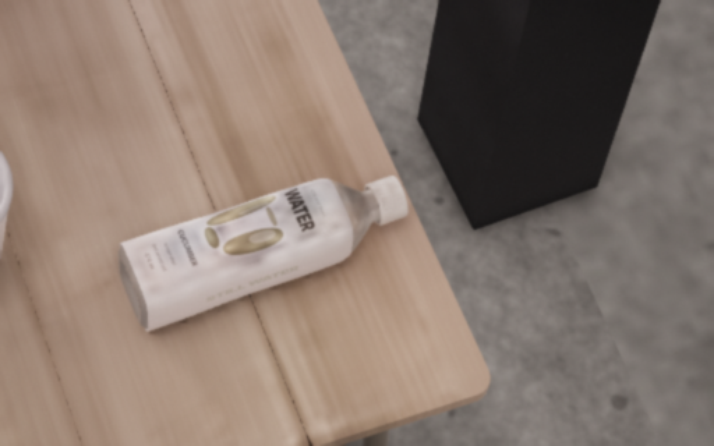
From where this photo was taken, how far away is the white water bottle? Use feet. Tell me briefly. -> The distance from the camera to the white water bottle is 5 ft.
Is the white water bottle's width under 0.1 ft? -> No
